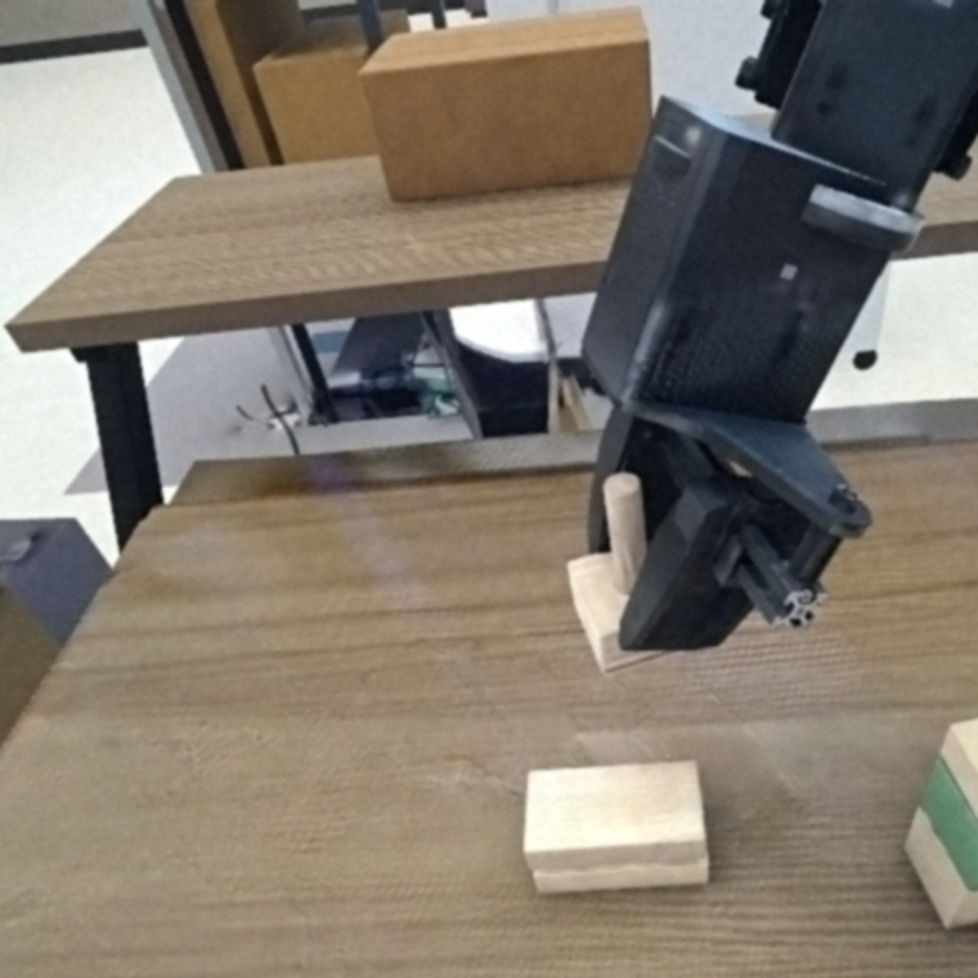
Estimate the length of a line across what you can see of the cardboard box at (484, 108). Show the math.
True size ≈ 14.7 cm
Opposite edges: (369, 122), (650, 89)
Apparent size = √((650 − 369)² + (122 − 89)²) = 283 px
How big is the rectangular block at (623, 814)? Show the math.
True size ≈ 6.0 cm
Opposite edges: (525, 821), (702, 809)
Apparent size = √((702 − 525)² + (821 − 809)²) = 177 px
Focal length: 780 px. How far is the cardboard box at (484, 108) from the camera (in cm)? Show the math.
Distance from the camera = focal length × true size ÷ apparent size = 780 × 14.7 ÷ 283 = 40.5 cm
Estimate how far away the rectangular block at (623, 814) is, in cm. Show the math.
Distance from the camera = focal length × true size ÷ apparent size = 780 × 6.0 ÷ 177 = 26.4 cm
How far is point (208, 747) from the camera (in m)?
0.34
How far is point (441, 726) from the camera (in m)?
0.34
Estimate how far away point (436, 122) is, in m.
0.41
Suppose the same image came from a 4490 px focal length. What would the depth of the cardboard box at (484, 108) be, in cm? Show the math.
Distance from the camera = focal length × true size ÷ apparent size = 4490 × 14.7 ÷ 283 = 233.2 cm
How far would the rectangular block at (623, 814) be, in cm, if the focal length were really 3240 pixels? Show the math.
Distance from the camera = focal length × true size ÷ apparent size = 3240 × 6.0 ÷ 177 = 109.8 cm
